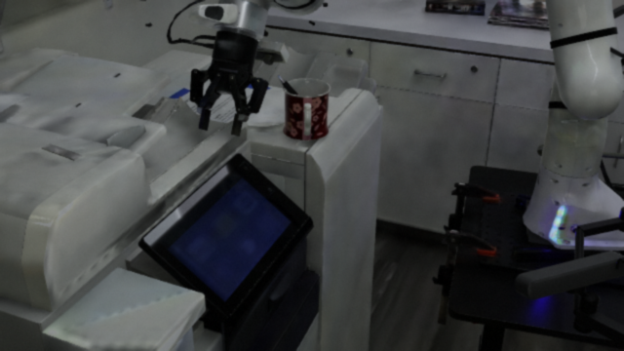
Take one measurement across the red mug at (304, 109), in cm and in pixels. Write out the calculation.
True size: about 8.4 cm
Edge pixels: (284, 109), (328, 109)
Size in the image = 328 - 284 = 44 px
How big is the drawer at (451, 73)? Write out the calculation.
True size: about 44.4 cm
Edge pixels: (369, 62), (497, 80)
Size in the image = sqrt((497 - 369)^2 + (80 - 62)^2) = 129 px
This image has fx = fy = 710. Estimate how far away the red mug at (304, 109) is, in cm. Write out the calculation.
Depth = focal length * true size / size in the image = 710 * 8.4 / 44 = 135.5 cm
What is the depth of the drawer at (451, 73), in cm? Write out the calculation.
Depth = focal length * true size / size in the image = 710 * 44.4 / 129 = 244.4 cm
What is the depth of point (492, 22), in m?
2.470
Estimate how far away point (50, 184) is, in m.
0.923
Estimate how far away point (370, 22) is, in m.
2.494
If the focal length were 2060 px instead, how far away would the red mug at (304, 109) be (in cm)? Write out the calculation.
Depth = focal length * true size / size in the image = 2060 * 8.4 / 44 = 393.3 cm
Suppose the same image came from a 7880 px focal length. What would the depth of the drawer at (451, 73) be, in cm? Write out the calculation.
Depth = focal length * true size / size in the image = 7880 * 44.4 / 129 = 2712.2 cm
